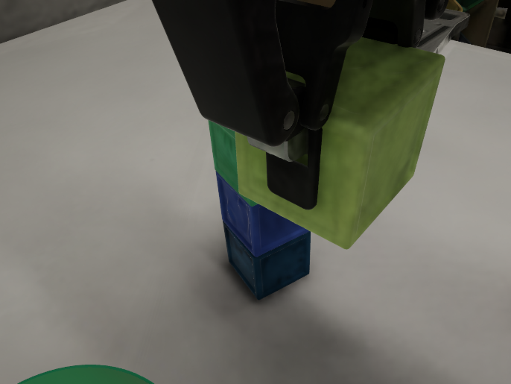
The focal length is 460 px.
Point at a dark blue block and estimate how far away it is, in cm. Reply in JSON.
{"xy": [271, 268], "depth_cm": 37.5}
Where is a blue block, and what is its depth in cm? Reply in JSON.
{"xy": [267, 232], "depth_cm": 34.5}
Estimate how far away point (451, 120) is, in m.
0.570
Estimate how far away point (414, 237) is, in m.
0.430
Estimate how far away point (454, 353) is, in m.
0.340
